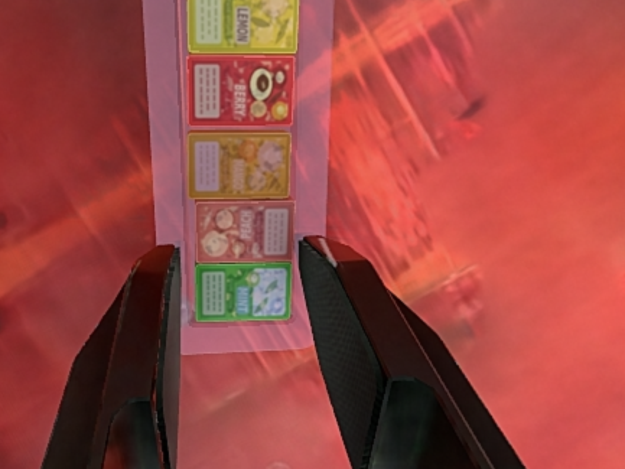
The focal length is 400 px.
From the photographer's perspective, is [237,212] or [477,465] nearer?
[477,465]

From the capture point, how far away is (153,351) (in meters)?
0.059

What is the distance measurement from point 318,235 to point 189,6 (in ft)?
0.206

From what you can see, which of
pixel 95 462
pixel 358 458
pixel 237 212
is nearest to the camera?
pixel 95 462

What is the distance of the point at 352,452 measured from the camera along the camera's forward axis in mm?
79

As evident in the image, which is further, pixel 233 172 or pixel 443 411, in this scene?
pixel 233 172

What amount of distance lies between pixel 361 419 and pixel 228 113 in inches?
2.55

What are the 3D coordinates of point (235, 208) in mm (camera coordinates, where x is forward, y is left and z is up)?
(97, 20, 7)

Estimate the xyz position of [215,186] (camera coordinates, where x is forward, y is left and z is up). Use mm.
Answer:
(94, 25, 12)

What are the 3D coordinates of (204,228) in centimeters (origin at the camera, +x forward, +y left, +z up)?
(9.6, 2.8, 0.2)

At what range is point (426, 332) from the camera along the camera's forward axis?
7.9 cm

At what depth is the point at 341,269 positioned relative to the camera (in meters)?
0.080

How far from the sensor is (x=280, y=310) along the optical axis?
110mm

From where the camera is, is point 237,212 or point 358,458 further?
point 237,212

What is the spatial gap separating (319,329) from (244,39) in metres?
0.066

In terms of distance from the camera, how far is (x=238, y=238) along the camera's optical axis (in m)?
0.100

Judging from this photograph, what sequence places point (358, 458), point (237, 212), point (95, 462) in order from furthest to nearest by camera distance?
point (237, 212) → point (358, 458) → point (95, 462)

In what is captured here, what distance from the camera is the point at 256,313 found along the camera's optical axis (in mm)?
108

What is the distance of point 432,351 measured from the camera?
76 mm

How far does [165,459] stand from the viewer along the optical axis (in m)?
0.063

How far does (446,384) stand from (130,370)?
47 mm

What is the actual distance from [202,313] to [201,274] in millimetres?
11

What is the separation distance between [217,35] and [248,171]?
3.2 centimetres
